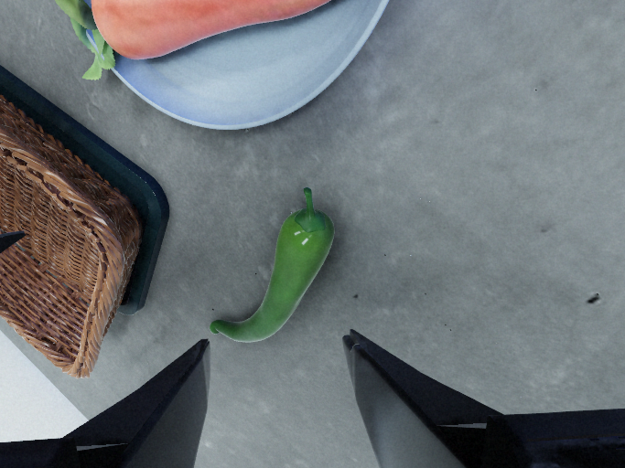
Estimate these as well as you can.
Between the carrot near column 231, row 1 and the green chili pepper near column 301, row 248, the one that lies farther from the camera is the green chili pepper.
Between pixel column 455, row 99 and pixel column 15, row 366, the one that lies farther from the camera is pixel column 15, row 366.
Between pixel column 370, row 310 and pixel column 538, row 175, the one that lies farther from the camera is pixel column 370, row 310.
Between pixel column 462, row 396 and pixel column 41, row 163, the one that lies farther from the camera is pixel column 41, row 163.
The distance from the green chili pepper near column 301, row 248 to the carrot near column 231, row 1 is 4.8 inches.
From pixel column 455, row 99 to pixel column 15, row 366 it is 25.7 inches.
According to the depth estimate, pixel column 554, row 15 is 6.5 inches from the camera.
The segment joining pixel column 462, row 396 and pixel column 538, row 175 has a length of 5.4 inches.
